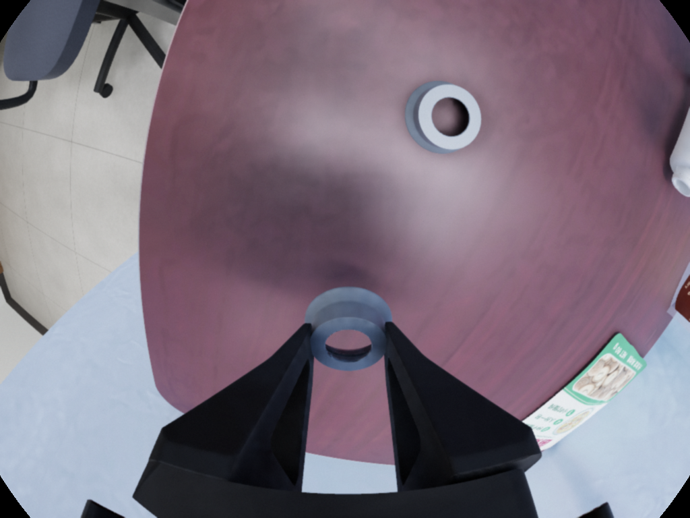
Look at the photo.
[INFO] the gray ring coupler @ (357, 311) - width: 1.1 inches.
